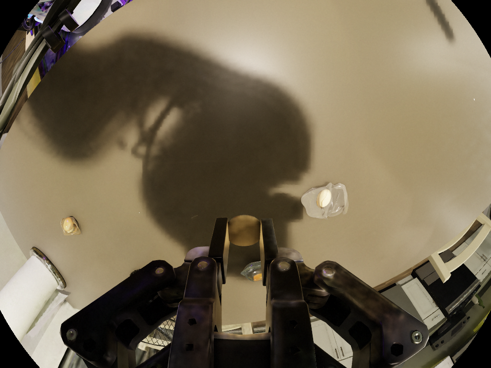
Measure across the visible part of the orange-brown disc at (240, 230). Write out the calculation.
Actual size ≈ 2.0 cm
Edges: (228, 230), (260, 230)
Size in pixels = 260 - 228 = 32 px
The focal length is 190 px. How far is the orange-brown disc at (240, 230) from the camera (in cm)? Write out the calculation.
Distance from the camera = focal length · actual size / size in pixels = 190 · 2.0 / 32 = 11.9 cm
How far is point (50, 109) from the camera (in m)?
0.183
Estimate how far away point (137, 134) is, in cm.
20.9
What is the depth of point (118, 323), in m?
0.046
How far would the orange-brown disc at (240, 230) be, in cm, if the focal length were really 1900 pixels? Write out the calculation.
Distance from the camera = focal length · actual size / size in pixels = 1900 · 2.0 / 32 = 118.8 cm
